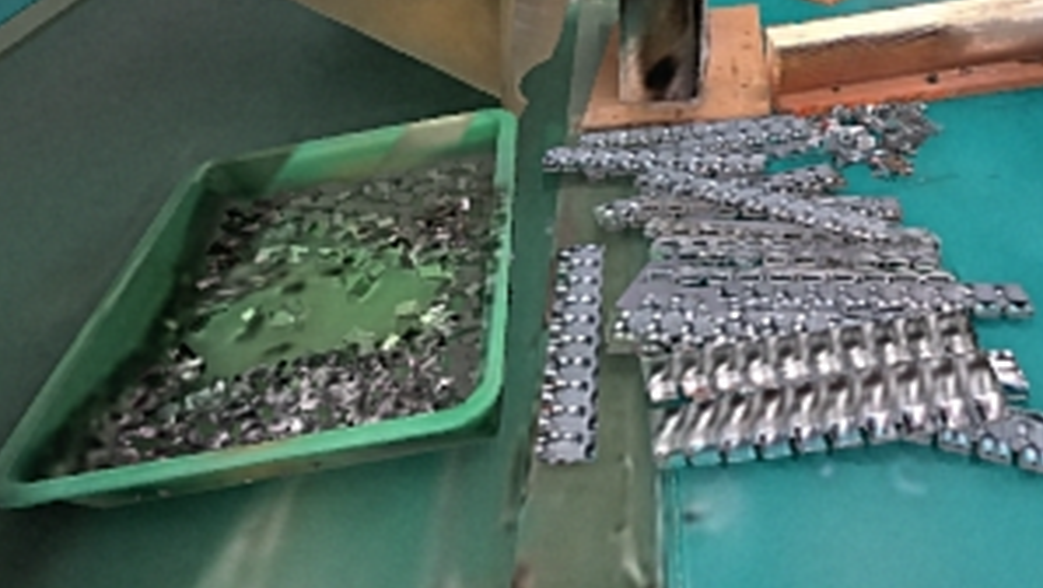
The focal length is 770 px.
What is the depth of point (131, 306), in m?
0.322
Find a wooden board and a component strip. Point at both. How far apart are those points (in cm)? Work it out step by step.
Wooden board: at (726, 47), depth ≈ 45.5 cm
Component strip: at (656, 372), depth ≈ 25.8 cm
Gap in the image plane ≈ 16.7 cm
Depth gap = 45.5 - 25.8 = 19.7 cm
Distance = sqrt(gap in the image plane^2 + depth gap^2) = sqrt(16.7^2 + 19.7^2) = 25.8 cm
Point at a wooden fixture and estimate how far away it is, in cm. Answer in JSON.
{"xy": [848, 57], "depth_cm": 38.5}
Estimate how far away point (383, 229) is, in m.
0.376
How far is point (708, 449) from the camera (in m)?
0.238
